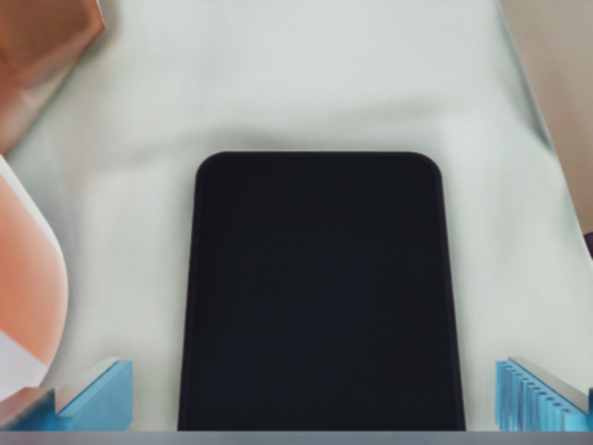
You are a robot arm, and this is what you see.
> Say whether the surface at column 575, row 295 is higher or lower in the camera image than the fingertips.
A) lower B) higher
B)
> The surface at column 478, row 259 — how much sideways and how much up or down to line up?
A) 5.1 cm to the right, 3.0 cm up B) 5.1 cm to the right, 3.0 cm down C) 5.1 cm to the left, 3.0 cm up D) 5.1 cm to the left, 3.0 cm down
A)
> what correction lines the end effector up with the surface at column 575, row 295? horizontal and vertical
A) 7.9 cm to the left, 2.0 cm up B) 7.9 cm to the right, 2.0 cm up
B)
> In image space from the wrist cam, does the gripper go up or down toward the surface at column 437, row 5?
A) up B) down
A)
